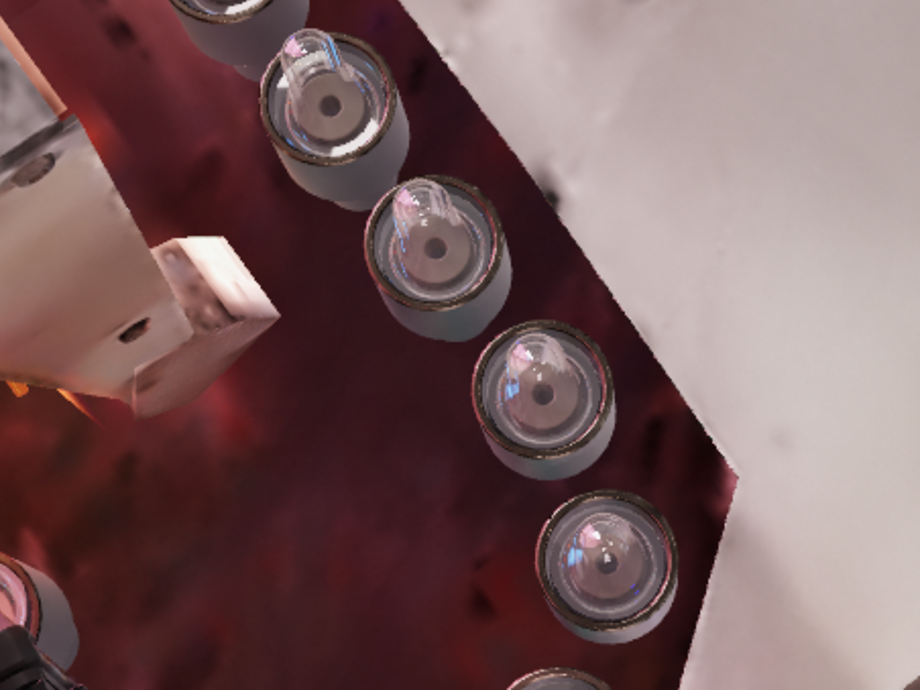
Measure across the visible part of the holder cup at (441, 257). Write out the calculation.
Real size ≈ 3.8 cm
Endpoints: (378, 289), (502, 227)
Size in the image = √((502 − 378)² + (289 − 227)²) = 139 px
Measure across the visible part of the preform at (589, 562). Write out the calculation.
Real size ≈ 3.1 cm
Endpoints: (549, 562), (663, 562)
Size in the image = 663 − 549 = 114 px
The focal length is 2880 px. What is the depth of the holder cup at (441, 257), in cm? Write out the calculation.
Distance from the camera = focal length × real size ÷ size in the image = 2880 × 3.8 ÷ 139 = 78.7 cm
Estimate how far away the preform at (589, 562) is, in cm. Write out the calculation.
Distance from the camera = focal length × real size ÷ size in the image = 2880 × 3.1 ÷ 114 = 78.3 cm
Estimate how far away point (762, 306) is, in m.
0.85
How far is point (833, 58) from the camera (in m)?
0.86
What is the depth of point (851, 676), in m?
0.83
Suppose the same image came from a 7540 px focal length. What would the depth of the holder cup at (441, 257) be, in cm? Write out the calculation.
Distance from the camera = focal length × real size ÷ size in the image = 7540 × 3.8 ÷ 139 = 206.1 cm
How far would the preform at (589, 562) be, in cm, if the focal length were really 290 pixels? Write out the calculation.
Distance from the camera = focal length × real size ÷ size in the image = 290 × 3.1 ÷ 114 = 7.9 cm
